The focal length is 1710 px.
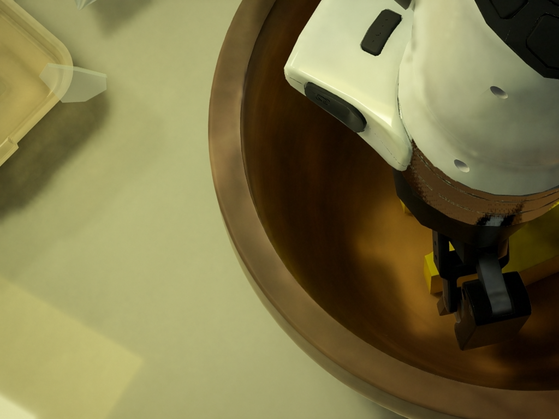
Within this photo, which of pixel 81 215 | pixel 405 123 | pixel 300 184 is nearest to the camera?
pixel 405 123

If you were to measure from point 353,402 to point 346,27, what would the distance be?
0.27 meters

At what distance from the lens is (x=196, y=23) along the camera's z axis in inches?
39.53

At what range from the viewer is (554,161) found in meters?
0.63

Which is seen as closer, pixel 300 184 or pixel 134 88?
pixel 300 184

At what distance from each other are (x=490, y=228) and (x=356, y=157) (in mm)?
199

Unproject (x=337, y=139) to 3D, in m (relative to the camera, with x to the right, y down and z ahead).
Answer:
(0.032, -0.038, 0.928)

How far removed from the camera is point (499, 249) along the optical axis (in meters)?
0.78

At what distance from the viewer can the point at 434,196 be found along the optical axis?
700 millimetres

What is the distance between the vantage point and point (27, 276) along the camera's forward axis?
0.95 m

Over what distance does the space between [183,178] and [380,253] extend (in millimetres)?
126

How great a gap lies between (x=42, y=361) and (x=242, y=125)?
20.0cm

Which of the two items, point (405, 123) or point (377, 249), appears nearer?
point (405, 123)

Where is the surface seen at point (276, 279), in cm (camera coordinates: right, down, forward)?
(-0.1, 3.2, 78.5)

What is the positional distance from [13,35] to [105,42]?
0.06 meters

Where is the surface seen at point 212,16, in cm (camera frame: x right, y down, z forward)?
(-4.0, -11.4, 100.5)

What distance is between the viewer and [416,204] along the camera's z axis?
752mm

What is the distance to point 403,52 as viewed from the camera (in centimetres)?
69.6

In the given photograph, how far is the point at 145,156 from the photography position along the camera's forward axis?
975mm

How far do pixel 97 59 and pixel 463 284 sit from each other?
312 millimetres

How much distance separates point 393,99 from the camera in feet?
2.26

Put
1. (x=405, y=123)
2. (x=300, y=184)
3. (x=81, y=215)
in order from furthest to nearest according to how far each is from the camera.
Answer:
(x=81, y=215), (x=300, y=184), (x=405, y=123)

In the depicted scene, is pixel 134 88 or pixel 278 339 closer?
pixel 278 339
